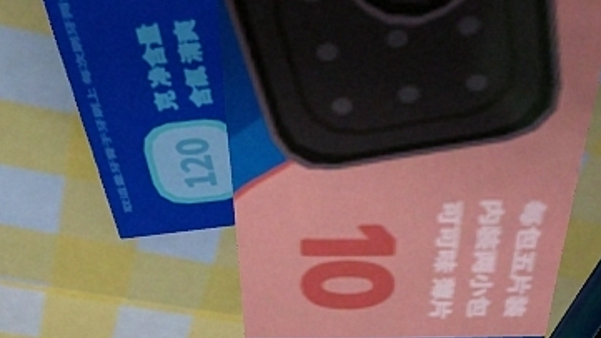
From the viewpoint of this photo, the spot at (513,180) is 13 centimetres away.
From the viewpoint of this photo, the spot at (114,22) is 21 centimetres away.
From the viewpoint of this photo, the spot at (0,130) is 28 centimetres away.
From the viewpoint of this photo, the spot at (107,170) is 24 centimetres away.
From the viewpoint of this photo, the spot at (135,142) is 23 centimetres away.
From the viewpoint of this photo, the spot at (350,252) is 14 centimetres away.
